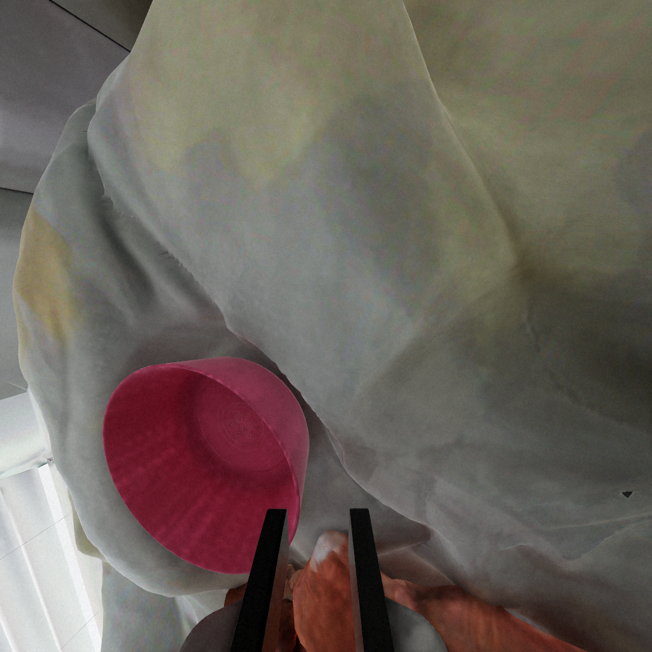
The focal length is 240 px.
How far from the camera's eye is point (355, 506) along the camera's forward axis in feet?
0.49

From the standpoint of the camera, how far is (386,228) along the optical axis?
6.8 centimetres

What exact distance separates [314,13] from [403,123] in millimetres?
36

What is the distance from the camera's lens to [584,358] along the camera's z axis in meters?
0.08

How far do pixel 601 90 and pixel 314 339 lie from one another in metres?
0.12

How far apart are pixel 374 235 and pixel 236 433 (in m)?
0.16

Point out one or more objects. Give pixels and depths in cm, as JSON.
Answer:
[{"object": "pink bowl", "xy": [189, 484], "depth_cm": 16.6}]

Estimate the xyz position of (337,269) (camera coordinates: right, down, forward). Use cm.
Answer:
(0.4, -1.8, 7.7)

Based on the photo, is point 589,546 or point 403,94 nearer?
point 403,94

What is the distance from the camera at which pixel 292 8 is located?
0.212 feet

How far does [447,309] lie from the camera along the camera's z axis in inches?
2.91

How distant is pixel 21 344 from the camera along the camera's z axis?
17.1 centimetres

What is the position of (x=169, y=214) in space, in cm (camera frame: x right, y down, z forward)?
(-8.1, -5.7, 12.5)

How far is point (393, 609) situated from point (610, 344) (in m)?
0.10

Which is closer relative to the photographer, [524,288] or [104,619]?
[524,288]

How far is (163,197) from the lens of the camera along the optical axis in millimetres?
123

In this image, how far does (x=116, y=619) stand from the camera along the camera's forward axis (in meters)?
0.28

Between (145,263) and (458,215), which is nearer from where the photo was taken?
(458,215)
